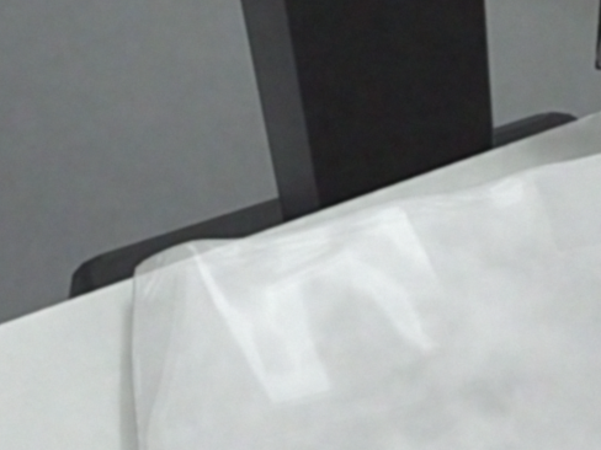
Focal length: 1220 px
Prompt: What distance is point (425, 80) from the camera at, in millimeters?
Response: 896 mm

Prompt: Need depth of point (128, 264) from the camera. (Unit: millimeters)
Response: 1202 mm

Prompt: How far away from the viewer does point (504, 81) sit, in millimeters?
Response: 1771 mm

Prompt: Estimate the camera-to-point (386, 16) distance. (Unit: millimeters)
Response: 854 mm

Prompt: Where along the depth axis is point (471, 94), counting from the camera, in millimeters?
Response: 917 mm

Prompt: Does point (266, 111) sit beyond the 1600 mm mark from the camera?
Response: no

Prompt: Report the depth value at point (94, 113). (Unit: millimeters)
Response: 1871 mm

